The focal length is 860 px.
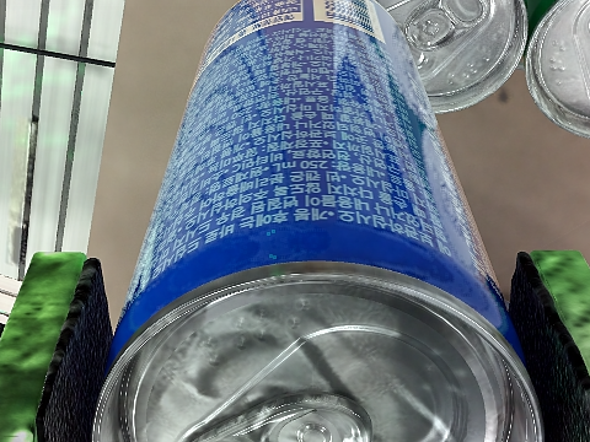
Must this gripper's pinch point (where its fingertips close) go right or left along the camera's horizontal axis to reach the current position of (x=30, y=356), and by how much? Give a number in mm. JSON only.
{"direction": "left", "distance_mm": 32}

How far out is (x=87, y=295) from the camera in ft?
0.354

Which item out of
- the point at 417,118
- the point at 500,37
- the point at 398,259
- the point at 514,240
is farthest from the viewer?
the point at 514,240

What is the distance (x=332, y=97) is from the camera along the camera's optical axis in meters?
0.130

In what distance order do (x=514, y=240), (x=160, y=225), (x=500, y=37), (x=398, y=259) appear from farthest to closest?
(x=514, y=240) → (x=500, y=37) → (x=160, y=225) → (x=398, y=259)

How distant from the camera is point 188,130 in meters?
0.142

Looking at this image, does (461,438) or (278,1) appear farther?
(278,1)

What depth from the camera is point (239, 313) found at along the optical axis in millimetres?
95

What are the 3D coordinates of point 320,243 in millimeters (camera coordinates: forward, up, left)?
(93, -2, -3)

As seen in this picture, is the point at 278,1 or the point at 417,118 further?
the point at 278,1

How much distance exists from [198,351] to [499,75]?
0.176 metres

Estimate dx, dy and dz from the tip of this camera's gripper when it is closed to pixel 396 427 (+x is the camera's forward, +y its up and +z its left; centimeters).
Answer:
(-2.5, -1.3, -1.0)

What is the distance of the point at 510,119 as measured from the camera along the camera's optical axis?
41.9 centimetres

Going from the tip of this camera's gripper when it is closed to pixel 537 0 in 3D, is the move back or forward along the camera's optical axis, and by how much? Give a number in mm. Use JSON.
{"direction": "forward", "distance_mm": 115}

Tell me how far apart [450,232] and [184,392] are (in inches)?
1.46

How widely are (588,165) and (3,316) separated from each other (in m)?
0.562

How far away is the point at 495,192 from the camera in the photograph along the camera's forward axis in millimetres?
447

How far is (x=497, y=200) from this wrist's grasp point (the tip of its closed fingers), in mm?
339

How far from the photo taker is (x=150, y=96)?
0.443 metres

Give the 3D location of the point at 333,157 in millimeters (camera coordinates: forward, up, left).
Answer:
(110, 8, -5)

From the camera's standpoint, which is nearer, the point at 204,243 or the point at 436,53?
the point at 204,243

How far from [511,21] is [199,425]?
0.174m

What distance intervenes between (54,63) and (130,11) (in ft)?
0.696

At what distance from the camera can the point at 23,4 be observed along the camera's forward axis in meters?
0.579

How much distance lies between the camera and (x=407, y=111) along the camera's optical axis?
0.138 metres

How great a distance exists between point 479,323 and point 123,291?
468 mm

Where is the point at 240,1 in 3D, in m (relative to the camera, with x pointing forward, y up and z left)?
(0.197, 0.050, 0.013)
